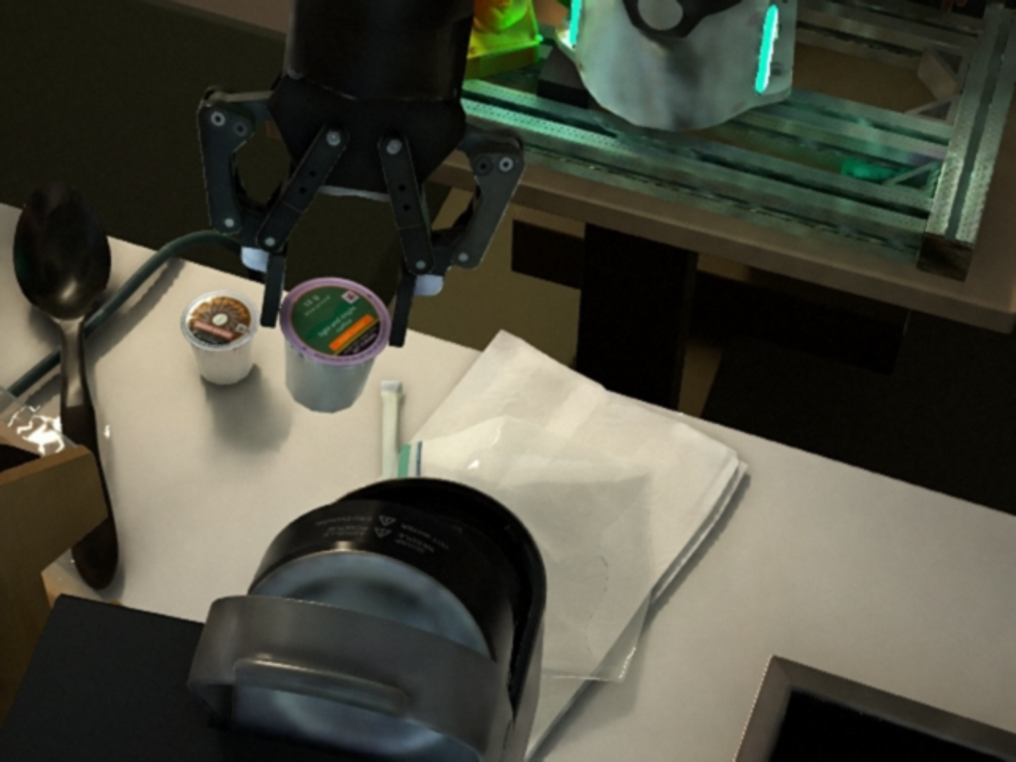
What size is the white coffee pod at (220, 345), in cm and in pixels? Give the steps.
Real span ≈ 6.0 cm
Opposite edges: (220, 290), (220, 383)
Span in pixels = 383 − 290 = 93 px
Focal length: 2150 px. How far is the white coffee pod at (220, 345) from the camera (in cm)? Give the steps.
Depth = focal length × real span ÷ span in pixels = 2150 × 6.0 ÷ 93 = 138.7 cm
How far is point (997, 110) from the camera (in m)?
1.67
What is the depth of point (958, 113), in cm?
167.1
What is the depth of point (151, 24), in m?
2.84
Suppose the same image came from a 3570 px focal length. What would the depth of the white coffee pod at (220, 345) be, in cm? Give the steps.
Depth = focal length × real span ÷ span in pixels = 3570 × 6.0 ÷ 93 = 230.3 cm
